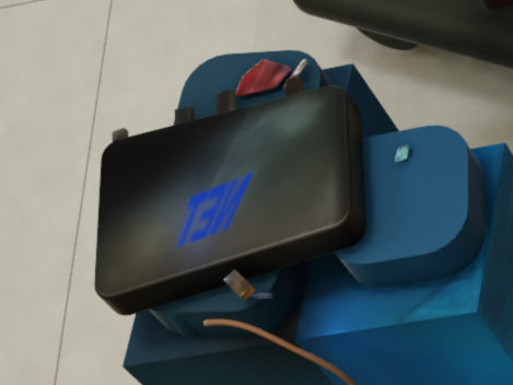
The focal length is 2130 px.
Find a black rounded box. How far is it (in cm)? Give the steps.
Position in the image: (222, 176)
Endpoints: (99, 198), (364, 167)
Apparent span = √((364 - 99)² + (198 - 167)²) = 267 px
True span ≈ 22.2 cm
Depth = focal length · true span / apparent span = 2130 · 22.2 / 267 = 177.1 cm
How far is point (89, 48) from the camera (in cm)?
232.4
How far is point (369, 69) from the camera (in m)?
2.161
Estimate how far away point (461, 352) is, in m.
1.672
